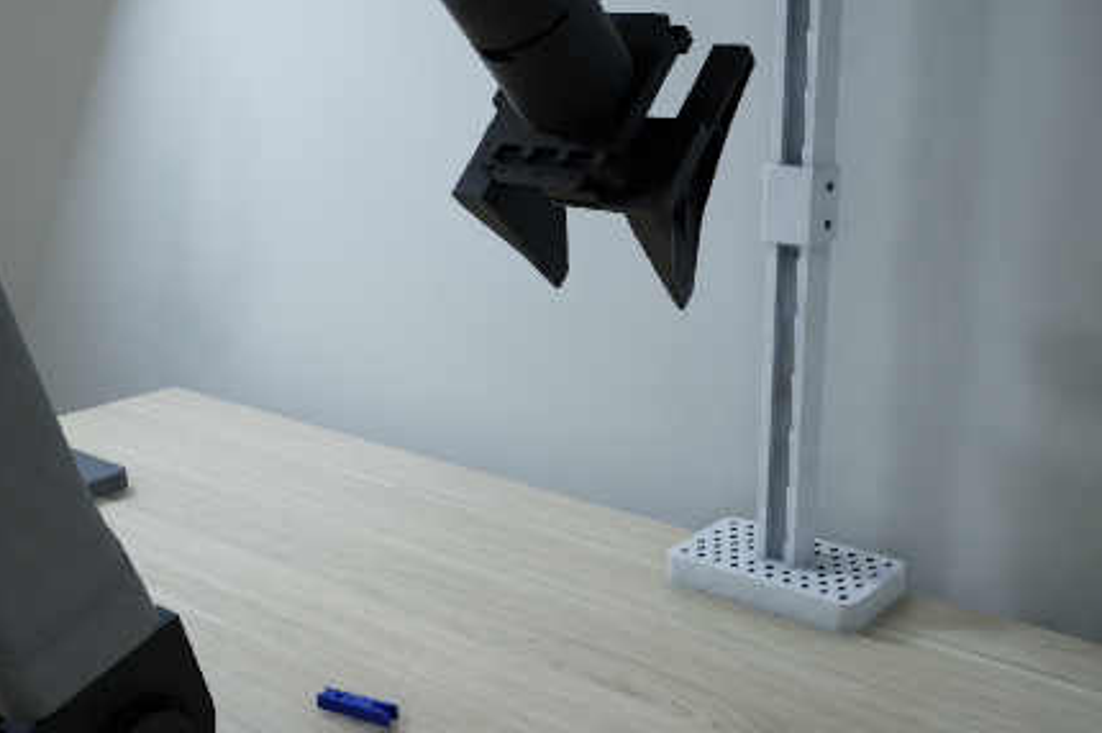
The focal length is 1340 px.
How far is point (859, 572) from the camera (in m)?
0.809
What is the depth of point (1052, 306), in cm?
76.5
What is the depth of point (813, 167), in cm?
75.2
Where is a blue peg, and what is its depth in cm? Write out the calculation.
Position in the image: (378, 716)
Edges: (317, 697), (396, 717)
Apparent size = √((396 − 317)² + (717 − 697)²) = 81 px
Physical size ≈ 4.3 cm
Depth = focal length × physical size / apparent size = 1340 × 4.3 / 81 = 71.1 cm
